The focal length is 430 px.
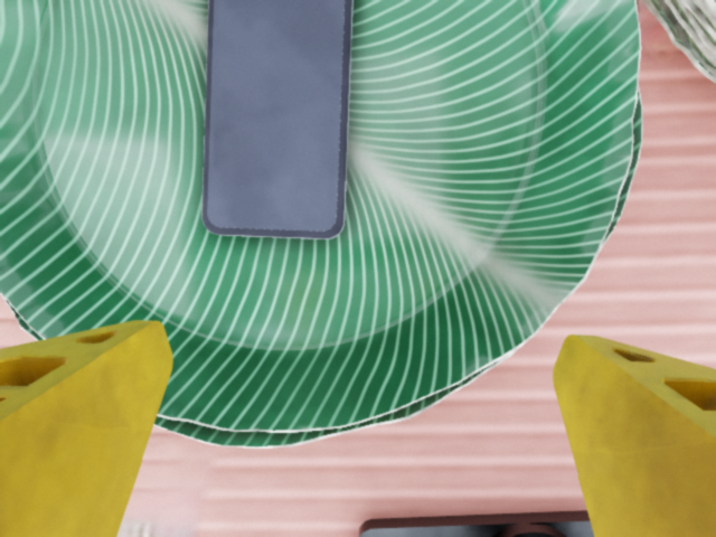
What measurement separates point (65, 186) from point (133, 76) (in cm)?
6.6

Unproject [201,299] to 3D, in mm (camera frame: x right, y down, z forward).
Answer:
(-79, 16, 218)

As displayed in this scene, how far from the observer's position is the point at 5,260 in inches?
7.91

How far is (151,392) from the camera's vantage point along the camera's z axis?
9.2 cm

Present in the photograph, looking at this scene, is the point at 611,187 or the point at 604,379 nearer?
the point at 604,379

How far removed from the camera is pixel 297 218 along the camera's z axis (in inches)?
8.16

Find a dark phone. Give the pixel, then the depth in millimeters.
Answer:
(278, 112), 207 millimeters

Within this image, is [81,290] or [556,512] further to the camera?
[556,512]

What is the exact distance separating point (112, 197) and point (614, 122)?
24.1cm

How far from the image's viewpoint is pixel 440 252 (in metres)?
0.21

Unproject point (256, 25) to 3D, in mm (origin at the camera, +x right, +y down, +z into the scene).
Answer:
(-49, -117, 206)

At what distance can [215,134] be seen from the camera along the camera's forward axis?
208mm

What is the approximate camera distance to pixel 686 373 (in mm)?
74

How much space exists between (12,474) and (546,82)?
23.5 centimetres

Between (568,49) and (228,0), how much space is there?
0.16 metres

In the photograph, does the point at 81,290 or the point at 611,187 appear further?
the point at 81,290

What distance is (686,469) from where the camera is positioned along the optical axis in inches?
2.36

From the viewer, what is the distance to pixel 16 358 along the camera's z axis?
0.239ft
